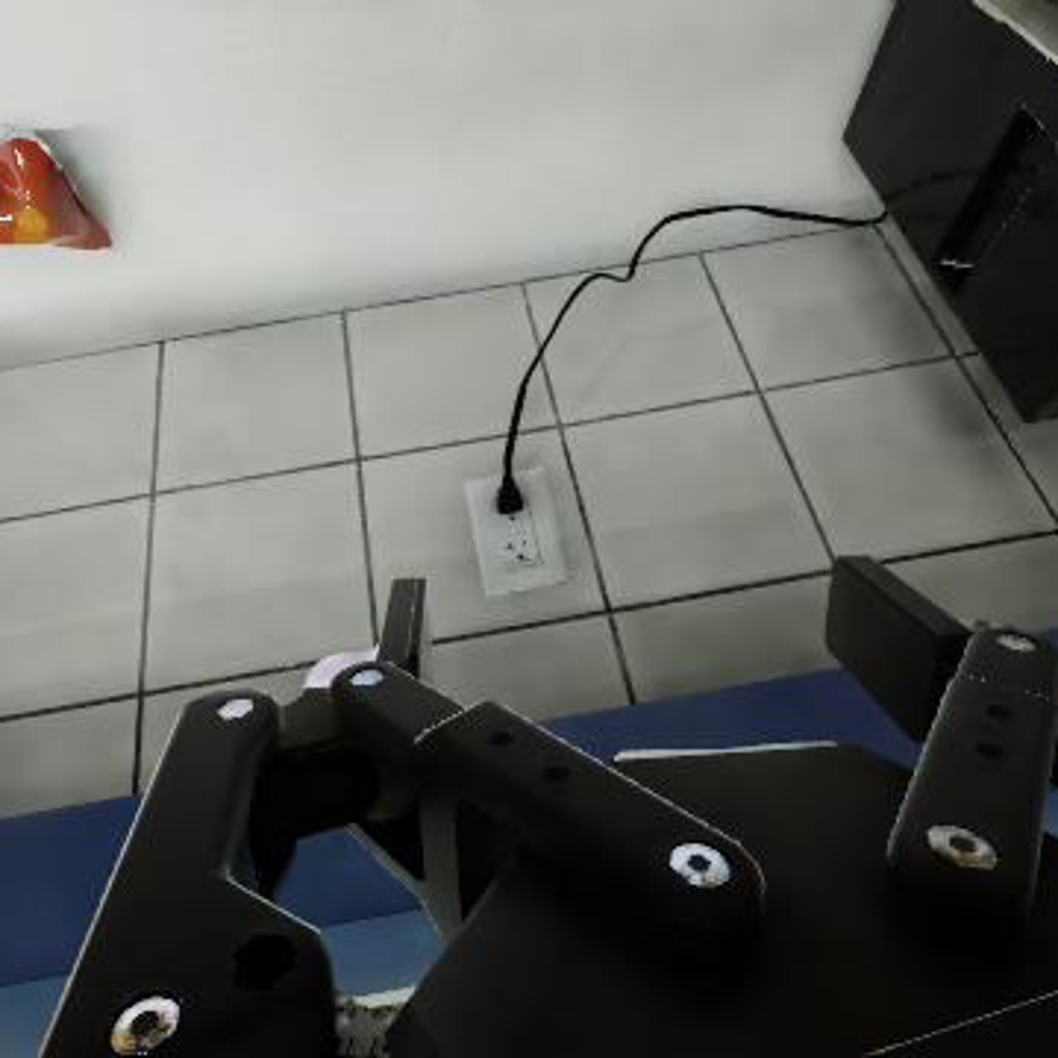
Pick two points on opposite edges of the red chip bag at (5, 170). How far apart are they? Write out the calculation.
Physical size ~ 9.4 cm
Endpoints: (5, 123), (5, 243)
Apparent size = 243 - 123 = 120 px
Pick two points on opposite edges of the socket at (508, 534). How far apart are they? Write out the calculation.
Physical size ~ 7.2 cm
Endpoints: (476, 540), (555, 526)
Apparent size = sqrt((555 - 476)**2 + (540 - 526)**2) = 80 px
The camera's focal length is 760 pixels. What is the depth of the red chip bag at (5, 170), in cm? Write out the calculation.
Distance = focal length * physical size / apparent size = 760 * 9.4 / 120 = 59.5 cm
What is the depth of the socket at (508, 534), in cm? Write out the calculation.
Distance = focal length * physical size / apparent size = 760 * 7.2 / 80 = 68.4 cm
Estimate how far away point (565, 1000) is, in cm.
6.6
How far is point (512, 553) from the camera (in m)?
0.673
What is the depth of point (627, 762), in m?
0.097
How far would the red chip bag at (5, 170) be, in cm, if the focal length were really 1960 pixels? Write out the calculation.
Distance = focal length * physical size / apparent size = 1960 * 9.4 / 120 = 153.5 cm
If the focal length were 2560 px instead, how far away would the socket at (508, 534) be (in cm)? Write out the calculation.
Distance = focal length * physical size / apparent size = 2560 * 7.2 / 80 = 230.4 cm
